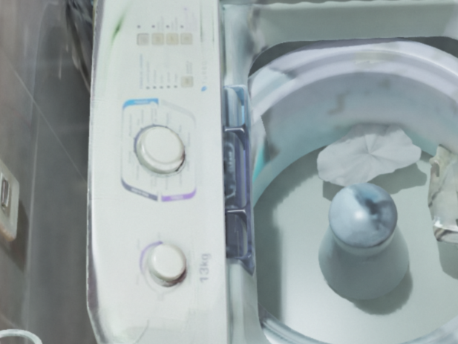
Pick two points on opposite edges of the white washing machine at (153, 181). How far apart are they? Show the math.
Physical size ≈ 17.1 cm
Endpoints: (87, 183), (224, 179)
Size in pixels = √((224 - 87)² + (183 - 179)²) = 137 px
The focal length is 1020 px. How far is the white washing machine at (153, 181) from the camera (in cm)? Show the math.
Distance = focal length · physical size / size in pixels = 1020 · 17.1 / 137 = 127.3 cm
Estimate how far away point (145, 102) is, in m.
1.28
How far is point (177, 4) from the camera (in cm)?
136.4
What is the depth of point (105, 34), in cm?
129.4
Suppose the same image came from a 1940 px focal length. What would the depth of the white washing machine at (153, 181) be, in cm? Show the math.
Distance = focal length · physical size / size in pixels = 1940 · 17.1 / 137 = 242.1 cm
